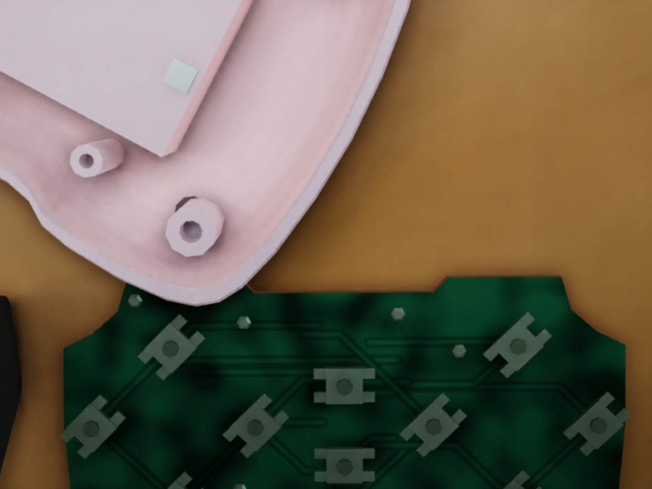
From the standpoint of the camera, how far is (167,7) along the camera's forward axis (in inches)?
4.10

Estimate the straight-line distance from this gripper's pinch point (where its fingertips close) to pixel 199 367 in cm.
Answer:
2.5

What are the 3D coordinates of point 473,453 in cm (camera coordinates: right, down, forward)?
(2.0, 2.8, 12.5)

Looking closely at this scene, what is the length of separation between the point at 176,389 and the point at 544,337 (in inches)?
1.91

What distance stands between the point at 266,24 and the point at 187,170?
21mm

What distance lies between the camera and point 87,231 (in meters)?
0.11

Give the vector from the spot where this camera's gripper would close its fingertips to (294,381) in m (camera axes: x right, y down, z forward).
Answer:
(-0.013, 0.005, 0.001)

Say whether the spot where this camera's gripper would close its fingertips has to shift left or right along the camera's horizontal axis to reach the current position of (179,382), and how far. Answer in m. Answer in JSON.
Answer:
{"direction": "left", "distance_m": 0.028}

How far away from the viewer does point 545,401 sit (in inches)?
4.88

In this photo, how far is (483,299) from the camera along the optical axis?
122 mm

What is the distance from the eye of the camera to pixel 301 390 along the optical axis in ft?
0.41

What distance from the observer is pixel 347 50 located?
114 mm

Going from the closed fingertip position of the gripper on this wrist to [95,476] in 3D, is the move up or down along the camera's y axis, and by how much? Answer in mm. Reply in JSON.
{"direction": "down", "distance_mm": 18}

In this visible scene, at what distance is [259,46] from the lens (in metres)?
0.12

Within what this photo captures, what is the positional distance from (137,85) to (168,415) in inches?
1.75

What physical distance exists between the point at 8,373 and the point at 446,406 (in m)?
0.06

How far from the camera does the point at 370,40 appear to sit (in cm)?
11.1

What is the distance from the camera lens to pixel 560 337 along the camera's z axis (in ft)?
0.40

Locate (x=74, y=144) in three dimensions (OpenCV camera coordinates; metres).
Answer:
(-0.032, -0.013, 0.118)

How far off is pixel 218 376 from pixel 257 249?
24mm

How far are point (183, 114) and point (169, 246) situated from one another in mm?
19

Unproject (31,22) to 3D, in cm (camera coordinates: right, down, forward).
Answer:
(-3.3, -2.5, 10.4)
